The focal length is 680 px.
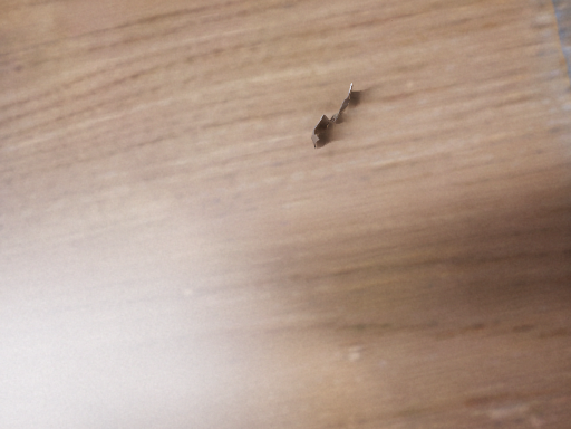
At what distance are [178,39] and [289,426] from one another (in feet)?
0.493

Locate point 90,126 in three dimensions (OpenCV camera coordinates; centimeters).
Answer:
(-7.4, -3.3, 25.6)

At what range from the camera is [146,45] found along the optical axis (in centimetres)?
25.9

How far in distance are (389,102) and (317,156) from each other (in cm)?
3.5

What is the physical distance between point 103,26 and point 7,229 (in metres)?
0.085

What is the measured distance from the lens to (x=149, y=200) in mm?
254

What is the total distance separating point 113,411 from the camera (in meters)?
0.247

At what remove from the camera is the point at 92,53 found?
25.8 cm

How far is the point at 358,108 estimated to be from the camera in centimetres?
25.7

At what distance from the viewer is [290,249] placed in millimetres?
252

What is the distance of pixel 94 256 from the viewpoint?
25.2cm

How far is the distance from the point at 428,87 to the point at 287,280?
0.298ft

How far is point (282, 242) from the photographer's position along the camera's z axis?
252 mm

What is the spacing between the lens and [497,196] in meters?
0.254

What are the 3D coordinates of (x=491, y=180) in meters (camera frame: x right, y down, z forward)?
(0.077, -0.013, 0.254)

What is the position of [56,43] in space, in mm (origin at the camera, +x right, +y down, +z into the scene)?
(-88, -65, 259)

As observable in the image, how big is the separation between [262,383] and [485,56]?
0.149m

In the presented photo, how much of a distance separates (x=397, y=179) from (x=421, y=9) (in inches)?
2.61
